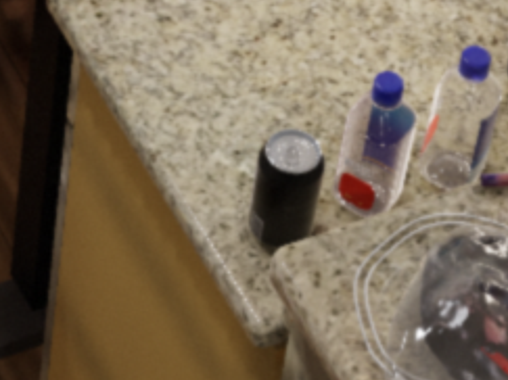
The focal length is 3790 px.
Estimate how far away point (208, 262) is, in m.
3.760
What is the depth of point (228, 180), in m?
3.810
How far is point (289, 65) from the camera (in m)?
3.916
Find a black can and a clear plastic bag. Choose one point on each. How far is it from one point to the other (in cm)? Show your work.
Black can: pixel (297, 178), depth ≈ 367.8 cm
Clear plastic bag: pixel (473, 335), depth ≈ 355.3 cm
Gap in the image plane ≈ 23.1 cm
Depth gap = 367.8 - 355.3 = 12.5 cm
Straight-line distance = √(gap in the image plane² + depth gap²) = √(23.1² + 12.5²) = 26.3 cm
